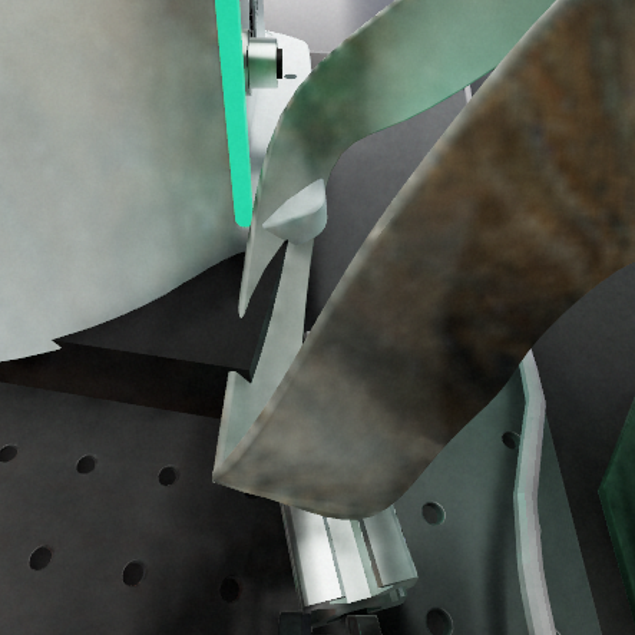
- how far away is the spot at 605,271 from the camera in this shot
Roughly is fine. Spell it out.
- Six centimetres
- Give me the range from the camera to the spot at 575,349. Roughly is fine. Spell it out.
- Nineteen centimetres
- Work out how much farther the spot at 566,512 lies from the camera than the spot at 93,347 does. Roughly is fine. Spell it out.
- Three centimetres
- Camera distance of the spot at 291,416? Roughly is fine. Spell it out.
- Seven centimetres
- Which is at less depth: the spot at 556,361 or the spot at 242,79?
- The spot at 242,79
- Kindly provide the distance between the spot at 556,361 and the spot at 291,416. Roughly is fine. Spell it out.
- Fifteen centimetres
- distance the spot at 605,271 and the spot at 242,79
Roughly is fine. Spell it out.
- Eight centimetres
